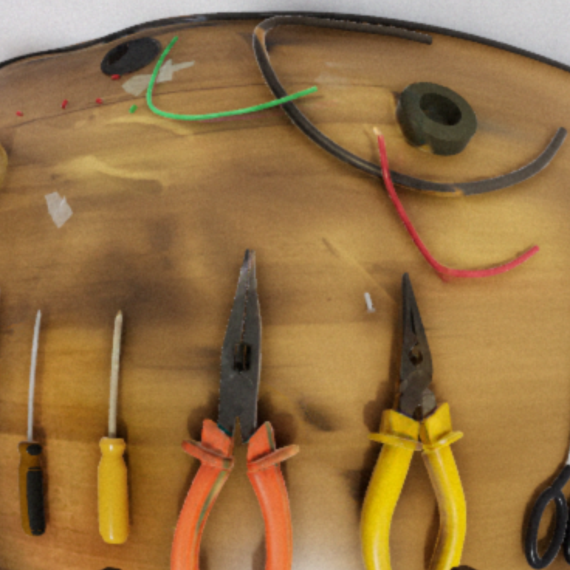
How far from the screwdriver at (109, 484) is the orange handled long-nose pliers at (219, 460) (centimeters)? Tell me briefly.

approx 6.2 cm

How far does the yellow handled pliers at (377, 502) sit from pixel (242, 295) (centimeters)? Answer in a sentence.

It comes to 12.5 cm.

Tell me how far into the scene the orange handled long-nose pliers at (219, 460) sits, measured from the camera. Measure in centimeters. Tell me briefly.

Around 15.8 cm.

